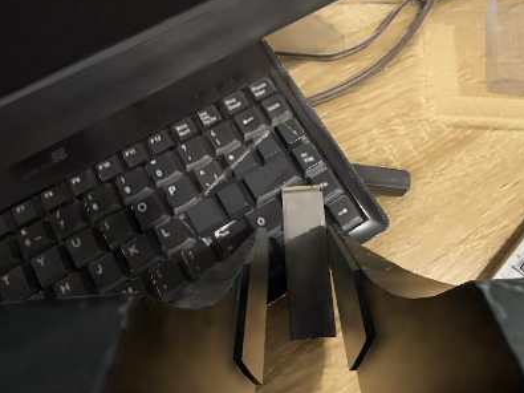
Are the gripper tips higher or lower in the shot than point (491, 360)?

higher

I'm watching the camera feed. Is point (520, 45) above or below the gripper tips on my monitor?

above

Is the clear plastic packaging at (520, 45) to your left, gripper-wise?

no

